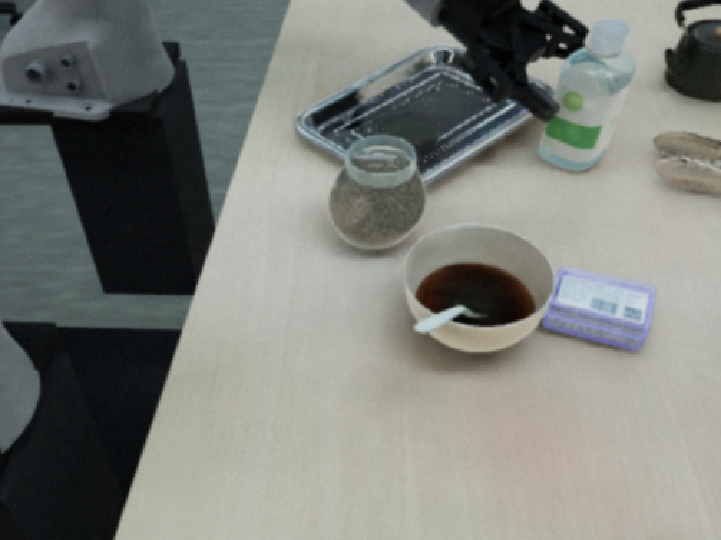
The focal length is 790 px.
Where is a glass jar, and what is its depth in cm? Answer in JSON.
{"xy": [394, 196], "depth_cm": 68.2}
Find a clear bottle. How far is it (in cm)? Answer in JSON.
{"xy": [602, 83], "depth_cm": 72.1}
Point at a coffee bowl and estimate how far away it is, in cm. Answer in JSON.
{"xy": [482, 271], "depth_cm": 67.0}
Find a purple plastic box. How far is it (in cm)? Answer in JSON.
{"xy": [607, 308], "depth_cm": 61.8}
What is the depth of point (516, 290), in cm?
65.1
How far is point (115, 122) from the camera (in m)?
0.921
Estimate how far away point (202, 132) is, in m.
2.184
